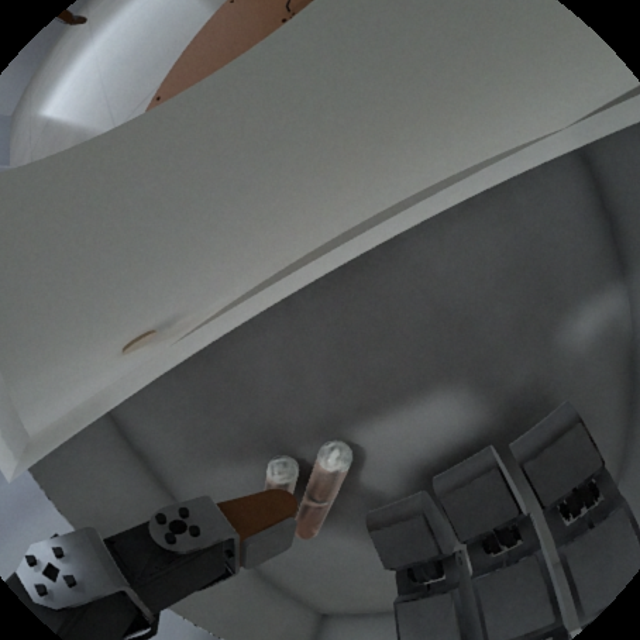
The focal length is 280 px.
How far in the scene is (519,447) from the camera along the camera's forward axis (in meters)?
0.08

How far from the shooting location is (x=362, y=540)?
132 millimetres

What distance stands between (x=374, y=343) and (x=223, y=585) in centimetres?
22.6

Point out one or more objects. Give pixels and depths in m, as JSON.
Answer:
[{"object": "reddish-brown capped tube", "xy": [310, 519], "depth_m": 0.113}]

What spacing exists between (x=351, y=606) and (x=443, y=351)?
0.28 m

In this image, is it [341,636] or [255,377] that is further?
[341,636]

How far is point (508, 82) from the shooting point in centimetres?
2.3

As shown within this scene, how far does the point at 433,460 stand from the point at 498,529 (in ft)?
0.15

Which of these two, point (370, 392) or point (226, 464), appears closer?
point (370, 392)

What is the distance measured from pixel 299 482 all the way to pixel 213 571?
0.07m

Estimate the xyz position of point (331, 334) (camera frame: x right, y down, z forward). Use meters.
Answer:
(0.004, 0.005, 0.103)

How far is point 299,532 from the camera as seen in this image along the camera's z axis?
119 millimetres

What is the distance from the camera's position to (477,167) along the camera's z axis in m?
0.09

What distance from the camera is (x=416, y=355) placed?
98 millimetres

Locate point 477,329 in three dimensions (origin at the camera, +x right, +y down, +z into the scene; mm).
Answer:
(58, 3, 91)

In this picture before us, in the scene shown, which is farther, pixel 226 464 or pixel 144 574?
pixel 226 464

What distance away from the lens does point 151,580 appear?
0.142ft

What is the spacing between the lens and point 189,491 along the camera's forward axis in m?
0.15
